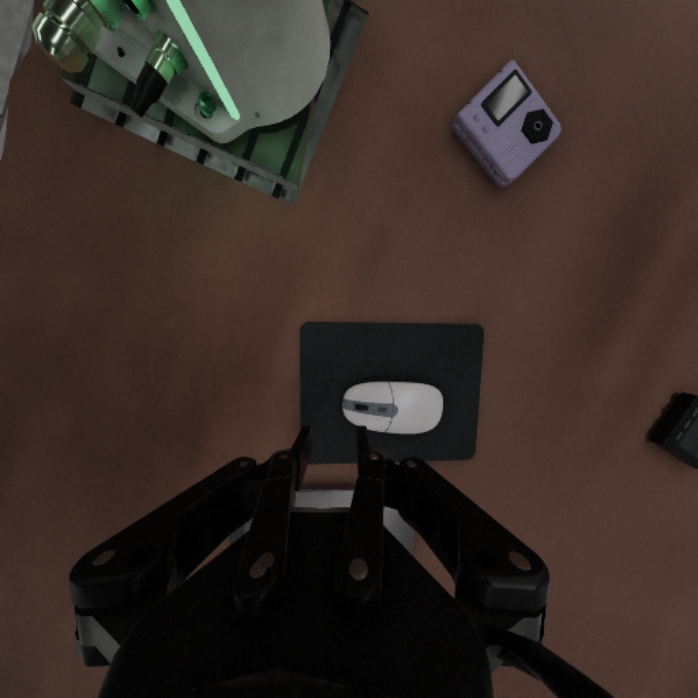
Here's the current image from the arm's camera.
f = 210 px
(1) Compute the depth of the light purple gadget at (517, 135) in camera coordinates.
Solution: 8.3 in.
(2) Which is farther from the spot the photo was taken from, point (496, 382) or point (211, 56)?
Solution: Point (496, 382).
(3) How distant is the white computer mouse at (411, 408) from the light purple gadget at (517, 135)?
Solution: 11.6 in.
